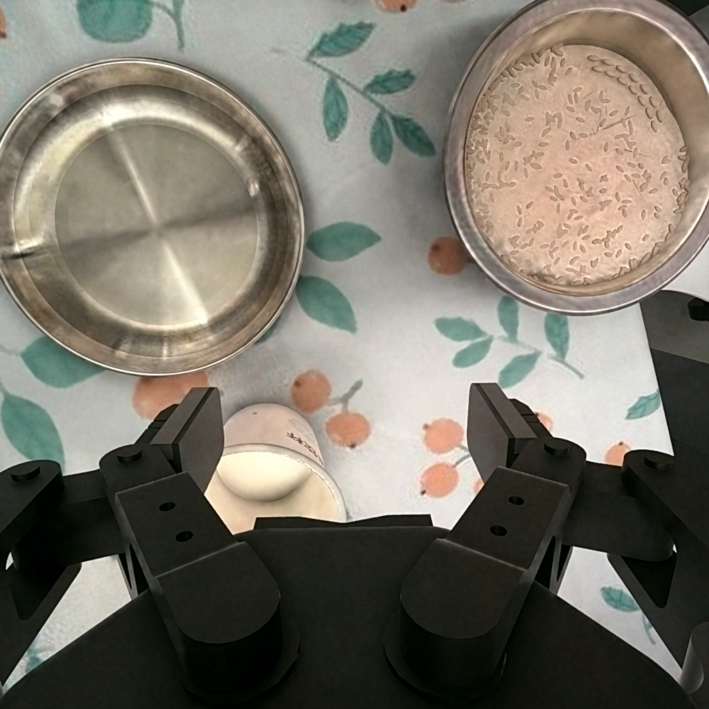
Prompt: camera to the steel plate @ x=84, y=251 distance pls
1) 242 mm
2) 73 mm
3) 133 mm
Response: 1)

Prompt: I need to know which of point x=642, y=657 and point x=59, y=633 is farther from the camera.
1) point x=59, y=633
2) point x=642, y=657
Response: 1)

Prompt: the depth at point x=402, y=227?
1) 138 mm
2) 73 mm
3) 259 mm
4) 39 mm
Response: 3)

